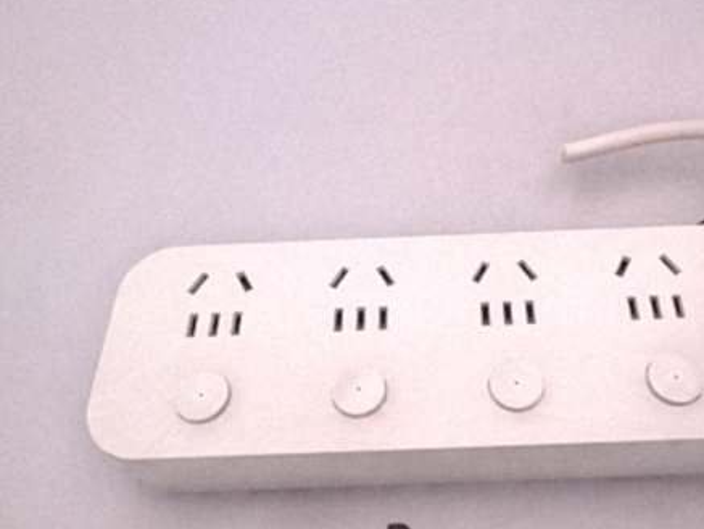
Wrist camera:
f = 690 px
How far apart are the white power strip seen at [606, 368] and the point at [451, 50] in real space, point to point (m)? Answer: around 0.176 meters
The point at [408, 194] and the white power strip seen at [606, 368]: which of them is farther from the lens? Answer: the point at [408, 194]
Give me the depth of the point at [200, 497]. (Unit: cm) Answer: around 20.9 centimeters
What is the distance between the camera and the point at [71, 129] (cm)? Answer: around 30.4 centimeters
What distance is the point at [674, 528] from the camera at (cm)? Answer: around 18.3 centimeters
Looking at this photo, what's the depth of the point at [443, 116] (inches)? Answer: around 11.1 inches
